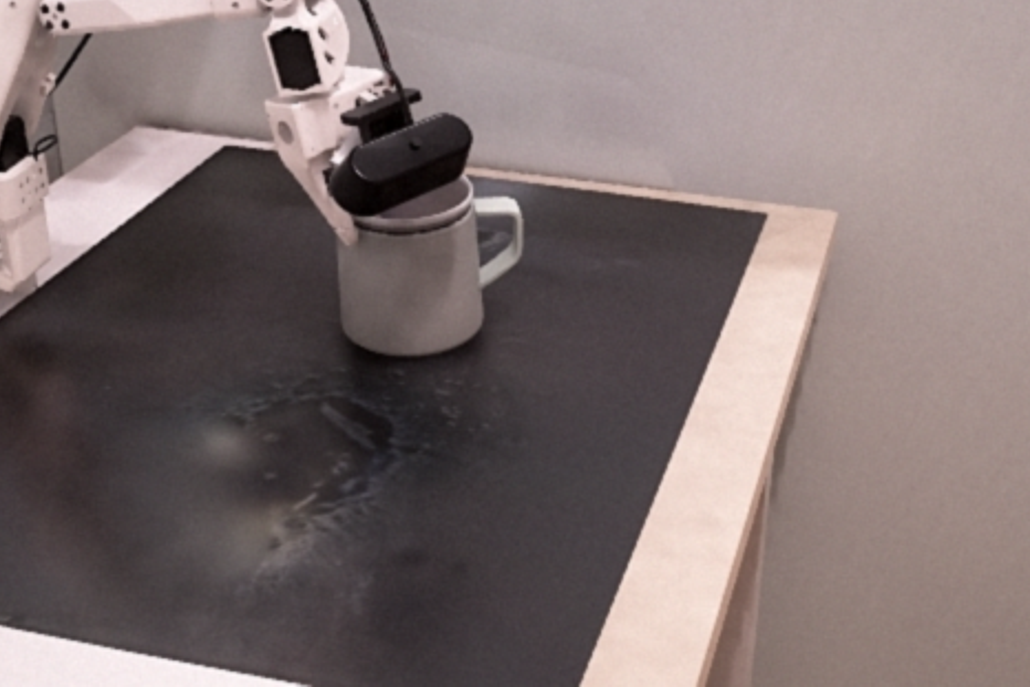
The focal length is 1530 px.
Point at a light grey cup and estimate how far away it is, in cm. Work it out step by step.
Pixel: (390, 301)
Edge pixels: (338, 271), (516, 260)
Span in the image = √((516 − 338)² + (271 − 260)²) = 178 px
Physical span ≈ 11.3 cm
Depth = focal length × physical span / span in the image = 1530 × 11.3 / 178 = 97.1 cm
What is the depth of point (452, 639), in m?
0.728
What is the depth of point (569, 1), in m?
1.180
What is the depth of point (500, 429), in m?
0.897
